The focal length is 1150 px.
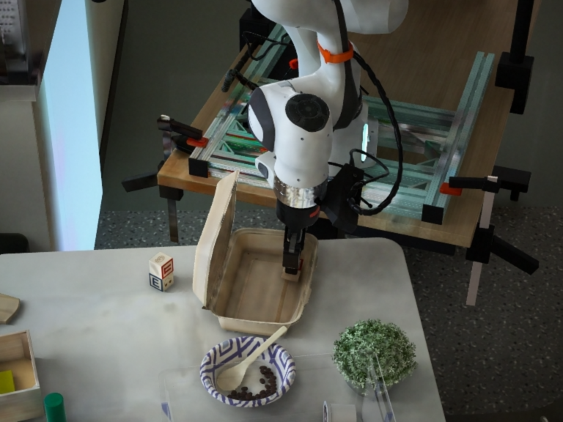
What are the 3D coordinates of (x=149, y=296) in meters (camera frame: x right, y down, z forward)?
(-0.228, 0.148, 1.989)

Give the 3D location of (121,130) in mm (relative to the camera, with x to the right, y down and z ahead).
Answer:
(-510, -256, 3659)

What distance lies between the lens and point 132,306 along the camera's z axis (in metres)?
1.968

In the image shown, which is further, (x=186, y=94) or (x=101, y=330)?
(x=186, y=94)

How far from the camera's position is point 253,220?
3.311 meters

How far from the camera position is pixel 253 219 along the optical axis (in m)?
3.317

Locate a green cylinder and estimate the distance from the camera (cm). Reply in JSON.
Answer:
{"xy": [53, 401], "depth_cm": 171.8}

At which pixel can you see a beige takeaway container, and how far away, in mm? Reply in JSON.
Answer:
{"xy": [251, 291], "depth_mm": 1992}

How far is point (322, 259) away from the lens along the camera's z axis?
206.9cm

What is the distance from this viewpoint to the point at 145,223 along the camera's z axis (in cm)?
329.8

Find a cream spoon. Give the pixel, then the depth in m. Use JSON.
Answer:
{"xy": [259, 349], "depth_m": 1.841}

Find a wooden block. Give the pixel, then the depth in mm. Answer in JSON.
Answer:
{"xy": [159, 266], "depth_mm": 1961}

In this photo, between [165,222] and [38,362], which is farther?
[165,222]

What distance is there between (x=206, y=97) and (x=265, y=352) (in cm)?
206.1

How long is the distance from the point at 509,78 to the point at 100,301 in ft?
3.330

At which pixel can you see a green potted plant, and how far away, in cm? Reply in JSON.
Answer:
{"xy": [384, 339], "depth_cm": 176.5}

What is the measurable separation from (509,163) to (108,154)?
1.238m

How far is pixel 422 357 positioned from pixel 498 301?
1227 mm

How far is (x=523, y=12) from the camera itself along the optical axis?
7.703 ft

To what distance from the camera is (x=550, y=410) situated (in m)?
2.193

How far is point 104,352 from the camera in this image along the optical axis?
188.3 centimetres

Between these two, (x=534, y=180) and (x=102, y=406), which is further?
(x=534, y=180)
